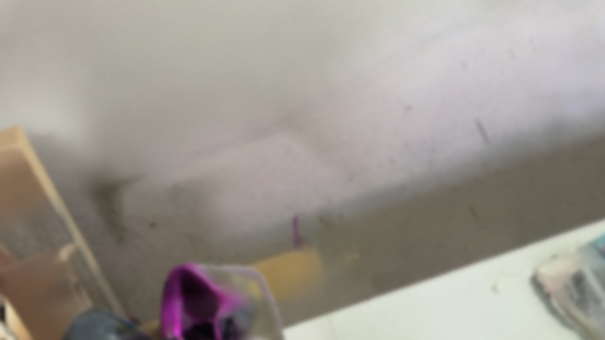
Range to the spot at x=180, y=281? [cm] Reply in plain English.

109.9 centimetres from the camera.

Range to the spot at x=229, y=327? [cm] Reply in plain English.

104.3 centimetres from the camera.

Range to the spot at x=247, y=281? [cm] Reply in plain English.

113.6 centimetres from the camera.

Range to the spot at x=267, y=301? [cm] Reply in plain English.

113.3 centimetres from the camera.

Range to the spot at x=209, y=287? [cm] Reply in plain English.

108.7 centimetres from the camera.

Range to the spot at x=217, y=283? [cm] Reply in plain English.

109.3 centimetres from the camera.

How much distance separates the camera from the spot at x=590, y=337? [cm] Reply in plain English.

Looks like 116.0 centimetres.

